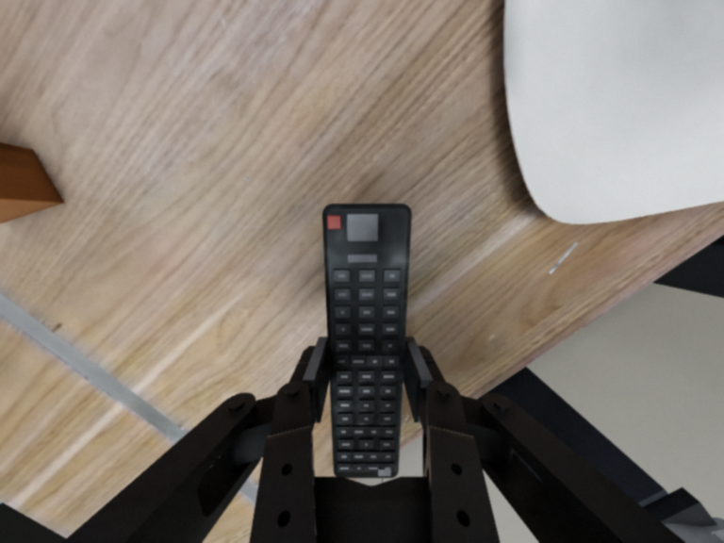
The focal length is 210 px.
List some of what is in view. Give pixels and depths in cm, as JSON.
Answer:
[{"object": "black tv remote", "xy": [354, 277], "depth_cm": 10.1}]

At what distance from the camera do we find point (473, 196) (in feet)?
0.512

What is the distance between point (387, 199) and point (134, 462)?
358 millimetres

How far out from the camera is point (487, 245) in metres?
0.164

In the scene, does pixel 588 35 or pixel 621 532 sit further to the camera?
pixel 588 35

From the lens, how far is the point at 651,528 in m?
0.045

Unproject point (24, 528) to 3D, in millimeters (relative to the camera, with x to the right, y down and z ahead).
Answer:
(-1227, 935, 768)

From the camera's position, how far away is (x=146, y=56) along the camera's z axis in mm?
136

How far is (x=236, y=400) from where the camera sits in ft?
0.246

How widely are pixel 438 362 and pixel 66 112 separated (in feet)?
1.089

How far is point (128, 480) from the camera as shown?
0.221 m

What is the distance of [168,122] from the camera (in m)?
0.145

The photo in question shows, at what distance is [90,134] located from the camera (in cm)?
14.6

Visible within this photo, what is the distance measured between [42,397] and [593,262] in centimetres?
49.8

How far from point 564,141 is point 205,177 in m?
0.245

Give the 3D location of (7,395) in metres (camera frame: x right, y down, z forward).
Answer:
(-0.330, 0.115, 0.196)

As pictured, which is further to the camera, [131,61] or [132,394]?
[132,394]

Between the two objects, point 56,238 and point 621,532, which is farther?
point 56,238
